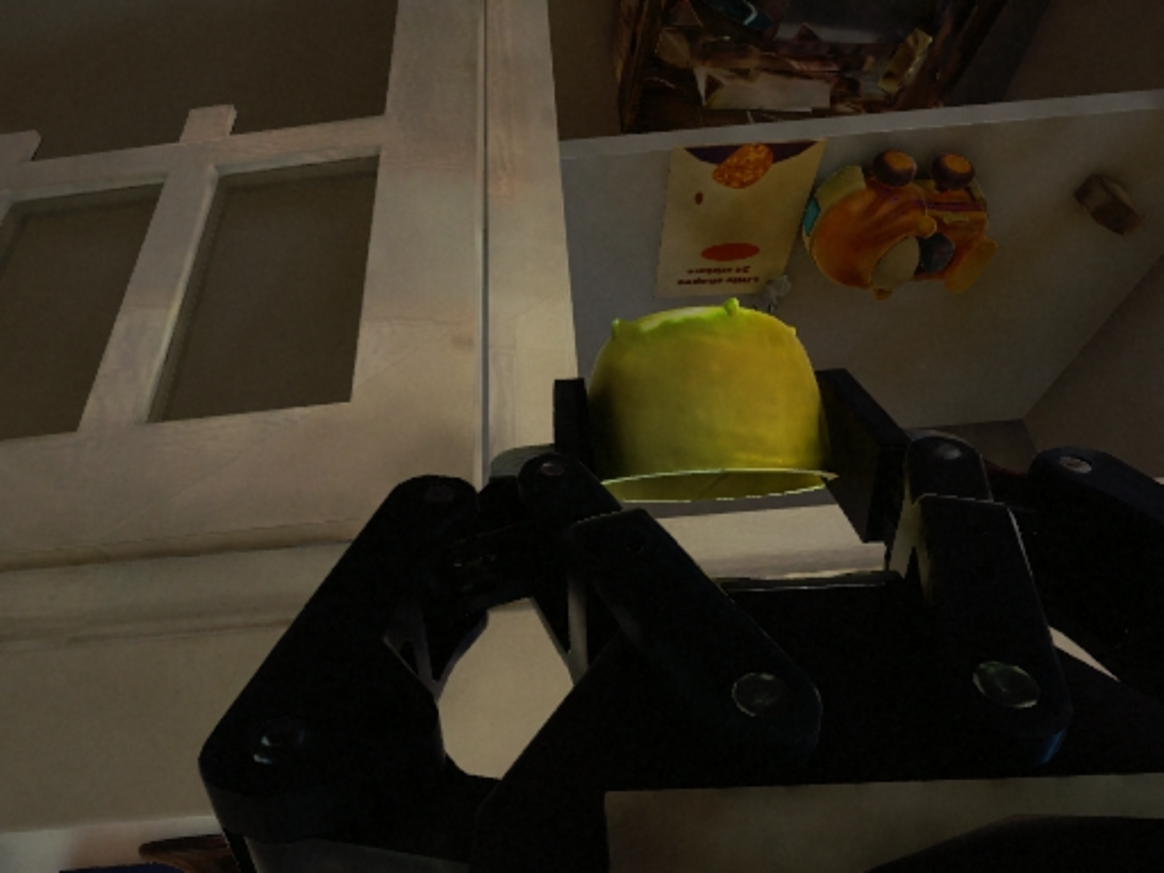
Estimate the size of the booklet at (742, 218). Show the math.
Physical size ~ 10.4 cm
Edges: (664, 208), (797, 225)
Size in the image = sqrt((797 - 664)**2 + (225 - 208)**2) = 134 px
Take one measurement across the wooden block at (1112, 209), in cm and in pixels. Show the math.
Physical size ~ 5.2 cm
Edges: (1085, 182), (1134, 230)
Size in the image = sqrt((1134 - 1085)**2 + (230 - 182)**2) = 69 px
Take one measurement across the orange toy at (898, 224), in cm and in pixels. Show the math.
Physical size ~ 8.9 cm
Edges: (891, 150), (904, 283)
Size in the image = sqrt((904 - 891)**2 + (283 - 150)**2) = 134 px
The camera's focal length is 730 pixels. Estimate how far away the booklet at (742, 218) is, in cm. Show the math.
Distance = focal length * physical size / size in the image = 730 * 10.4 / 134 = 56.7 cm
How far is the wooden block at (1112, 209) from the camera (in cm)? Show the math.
Distance = focal length * physical size / size in the image = 730 * 5.2 / 69 = 55.0 cm
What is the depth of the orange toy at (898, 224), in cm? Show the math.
Distance = focal length * physical size / size in the image = 730 * 8.9 / 134 = 48.5 cm
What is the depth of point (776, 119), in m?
0.698
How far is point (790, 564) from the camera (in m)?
0.306
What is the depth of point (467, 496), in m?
0.115
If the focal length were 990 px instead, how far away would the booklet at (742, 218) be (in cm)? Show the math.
Distance = focal length * physical size / size in the image = 990 * 10.4 / 134 = 76.8 cm
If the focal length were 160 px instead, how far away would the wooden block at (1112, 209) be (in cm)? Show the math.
Distance = focal length * physical size / size in the image = 160 * 5.2 / 69 = 12.1 cm
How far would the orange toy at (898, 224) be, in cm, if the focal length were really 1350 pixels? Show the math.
Distance = focal length * physical size / size in the image = 1350 * 8.9 / 134 = 89.7 cm
